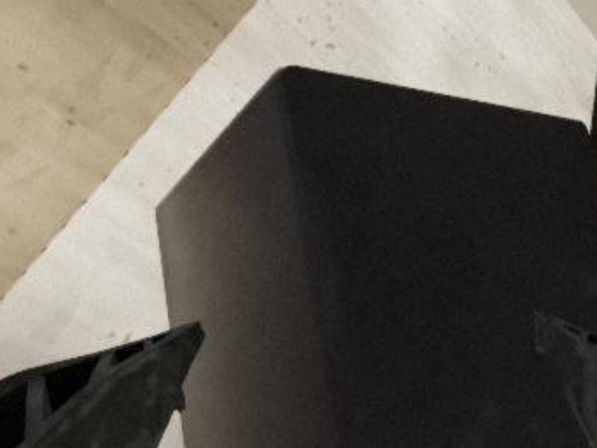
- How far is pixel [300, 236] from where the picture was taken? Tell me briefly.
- Depth: 12.5 cm.
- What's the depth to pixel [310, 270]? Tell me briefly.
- 12.2 cm or so.
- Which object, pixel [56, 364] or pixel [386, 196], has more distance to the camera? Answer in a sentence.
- Pixel [386, 196] is the farther one.
